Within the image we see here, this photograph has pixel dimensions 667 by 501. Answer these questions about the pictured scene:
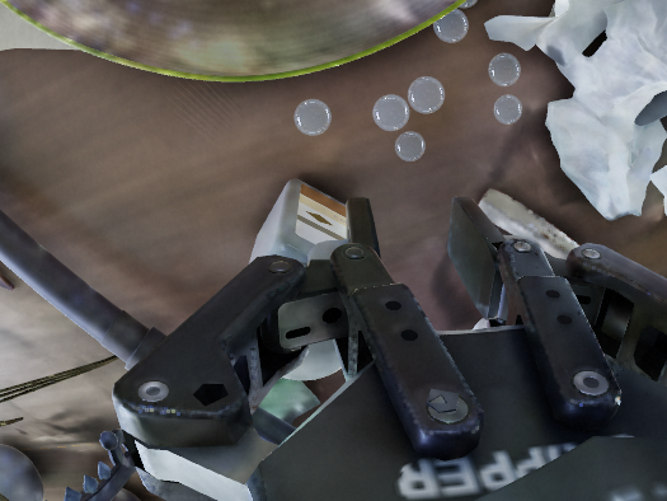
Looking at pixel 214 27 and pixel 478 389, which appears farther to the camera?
pixel 214 27

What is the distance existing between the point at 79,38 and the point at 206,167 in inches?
3.73

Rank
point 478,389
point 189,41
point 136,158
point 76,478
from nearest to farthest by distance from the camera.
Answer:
point 478,389
point 189,41
point 136,158
point 76,478

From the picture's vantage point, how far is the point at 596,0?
212 mm

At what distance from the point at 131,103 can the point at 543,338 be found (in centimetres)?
23.3

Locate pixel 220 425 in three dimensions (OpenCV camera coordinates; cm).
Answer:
(-1.8, 2.9, 7.8)

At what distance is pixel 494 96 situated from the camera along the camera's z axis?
0.804 feet

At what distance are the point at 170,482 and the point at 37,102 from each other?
0.794ft

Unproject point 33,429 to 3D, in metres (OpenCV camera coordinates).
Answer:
(-0.245, 0.154, 0.353)

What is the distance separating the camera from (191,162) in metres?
0.259

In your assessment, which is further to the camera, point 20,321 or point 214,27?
point 20,321

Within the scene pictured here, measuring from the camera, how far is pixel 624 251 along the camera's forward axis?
286 millimetres

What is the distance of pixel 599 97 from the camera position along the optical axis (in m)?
0.228

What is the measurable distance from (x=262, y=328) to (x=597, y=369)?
0.078m

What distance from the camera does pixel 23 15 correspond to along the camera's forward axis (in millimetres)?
175

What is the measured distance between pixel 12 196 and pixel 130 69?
0.115 metres

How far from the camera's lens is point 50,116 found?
0.807 ft

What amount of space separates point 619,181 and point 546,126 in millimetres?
51

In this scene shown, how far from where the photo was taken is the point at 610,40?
0.689ft

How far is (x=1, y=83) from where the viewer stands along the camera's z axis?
0.776ft

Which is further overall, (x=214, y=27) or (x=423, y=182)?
(x=423, y=182)

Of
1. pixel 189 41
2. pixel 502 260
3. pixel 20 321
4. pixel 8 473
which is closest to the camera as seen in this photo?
pixel 502 260

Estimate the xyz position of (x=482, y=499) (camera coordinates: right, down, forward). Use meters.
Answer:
(0.014, 0.024, 0.043)
